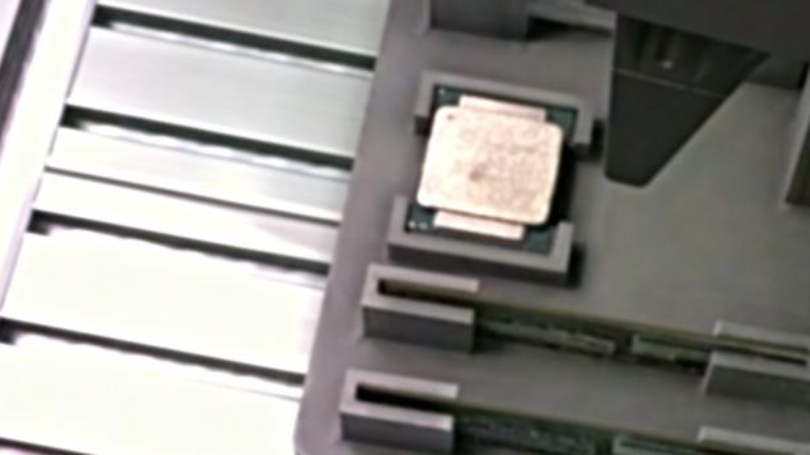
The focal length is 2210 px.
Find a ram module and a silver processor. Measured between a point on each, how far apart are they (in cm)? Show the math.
Ram module: at (606, 339), depth ≈ 69.3 cm
Silver processor: at (501, 186), depth ≈ 71.3 cm
Offset in the image plane ≈ 6.0 cm
Depth offset = 71.3 − 69.3 = 2.0 cm
Distance = √(offset in the image plane² + depth offset²) = √(6.0² + 2.0²) = 6.3 cm
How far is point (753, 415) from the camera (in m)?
0.70
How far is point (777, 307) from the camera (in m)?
0.72
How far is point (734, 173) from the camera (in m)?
0.74
